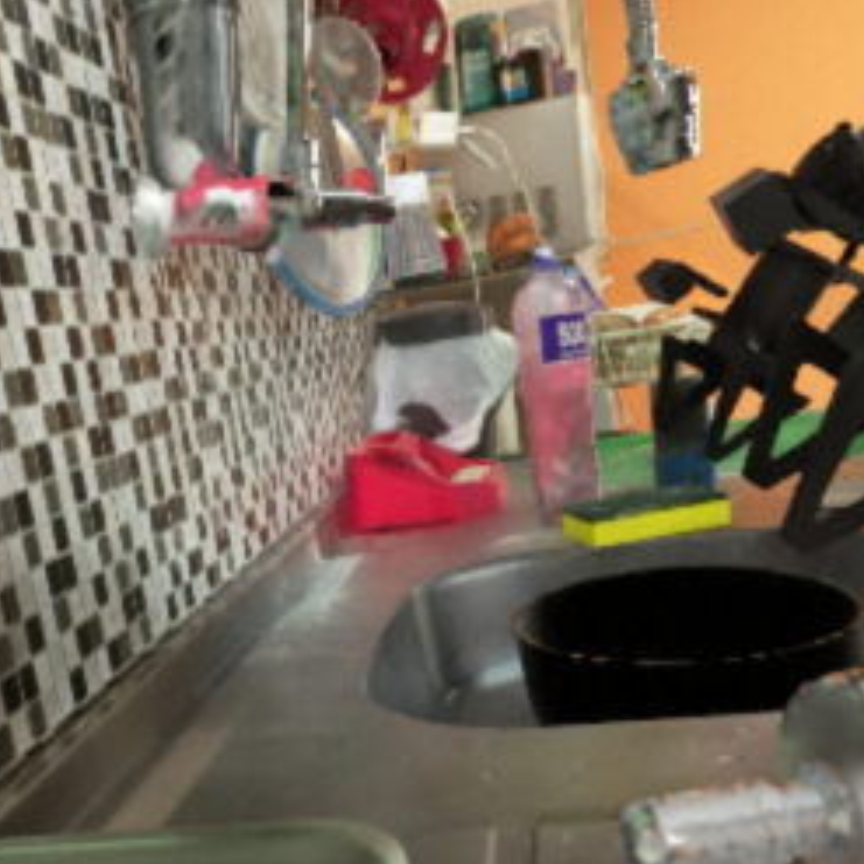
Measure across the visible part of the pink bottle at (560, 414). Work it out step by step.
Actual size ≈ 18.8 cm
Edges: (545, 280), (570, 502)
Size in pixels = √((570 − 545)² + (502 − 280)²) = 223 px
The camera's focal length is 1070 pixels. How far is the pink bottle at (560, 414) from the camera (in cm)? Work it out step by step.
Depth = focal length × actual size / size in pixels = 1070 × 18.8 / 223 = 90.2 cm
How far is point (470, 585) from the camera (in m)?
0.87
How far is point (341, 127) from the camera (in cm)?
102.0
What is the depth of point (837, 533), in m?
0.44
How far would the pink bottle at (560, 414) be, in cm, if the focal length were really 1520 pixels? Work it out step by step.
Depth = focal length × actual size / size in pixels = 1520 × 18.8 / 223 = 128.1 cm
